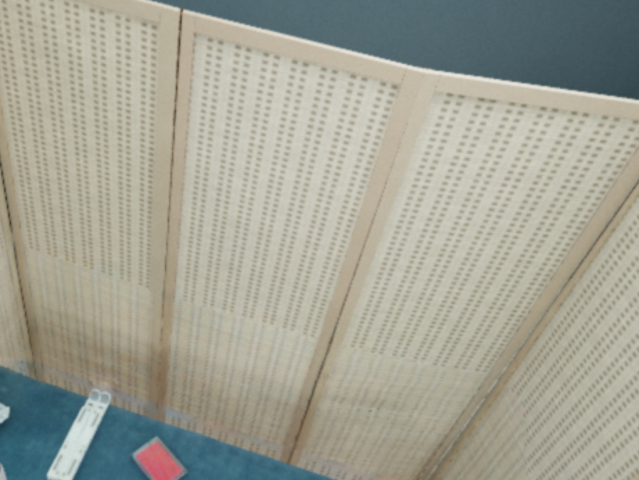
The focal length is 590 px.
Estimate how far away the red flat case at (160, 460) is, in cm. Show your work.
Real size ≈ 8.6 cm
Endpoints: (145, 474), (171, 452)
Apparent size = √((171 − 145)² + (474 − 452)²) = 34 px
Distance from the camera = focal length × real size / apparent size = 590 × 8.6 / 34 = 149.2 cm
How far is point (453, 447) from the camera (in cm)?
197.5
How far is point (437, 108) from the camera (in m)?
1.18
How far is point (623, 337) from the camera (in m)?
1.28
